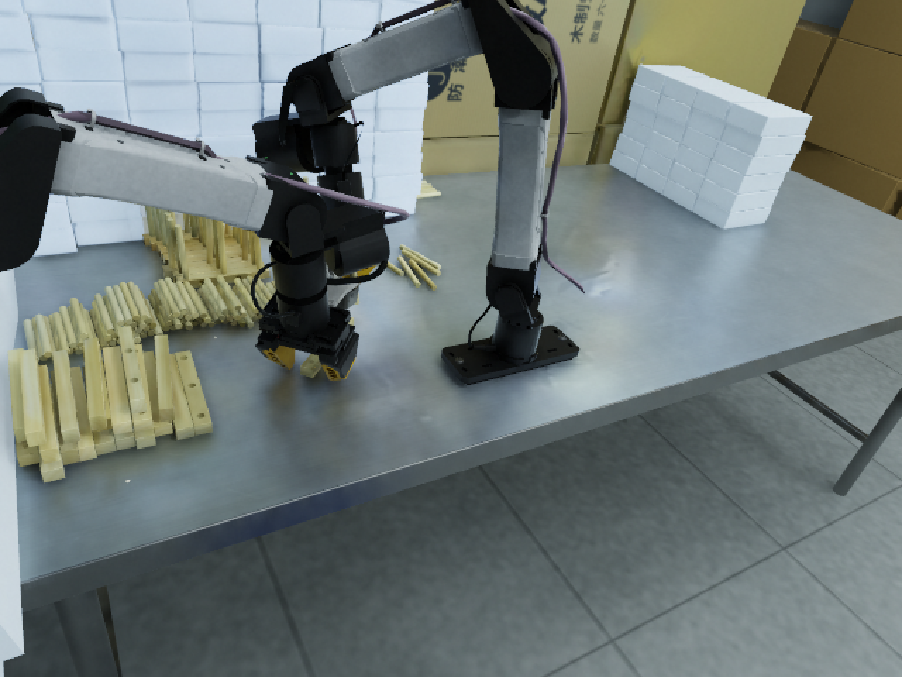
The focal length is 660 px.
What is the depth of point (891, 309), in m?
1.255
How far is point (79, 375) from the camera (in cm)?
75.1
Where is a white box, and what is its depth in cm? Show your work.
Location: (213, 90)
Endpoints: (199, 95), (260, 95)
Span in the image = 260 - 199 = 61 px
True span ≈ 9.0 cm
Depth = focal length × true span / span in the image = 660 × 9.0 / 61 = 97.4 cm
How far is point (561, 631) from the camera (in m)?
1.423
